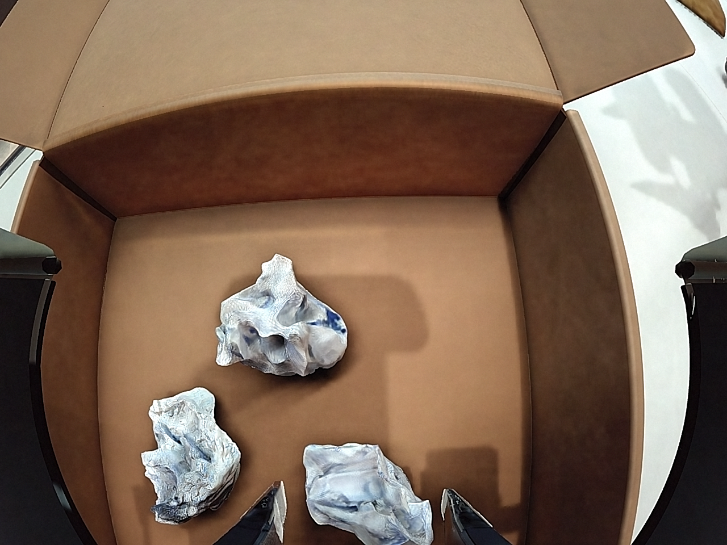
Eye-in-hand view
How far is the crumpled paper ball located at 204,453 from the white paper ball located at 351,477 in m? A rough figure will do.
0.05
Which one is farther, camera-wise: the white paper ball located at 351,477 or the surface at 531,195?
surface at 531,195
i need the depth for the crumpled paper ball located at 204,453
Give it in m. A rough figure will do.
0.10
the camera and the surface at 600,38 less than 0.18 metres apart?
Yes
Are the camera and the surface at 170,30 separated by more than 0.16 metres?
No
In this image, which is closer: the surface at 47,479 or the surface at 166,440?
surface at 47,479
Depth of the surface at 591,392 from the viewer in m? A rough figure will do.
0.08
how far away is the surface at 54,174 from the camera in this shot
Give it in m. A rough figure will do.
0.09
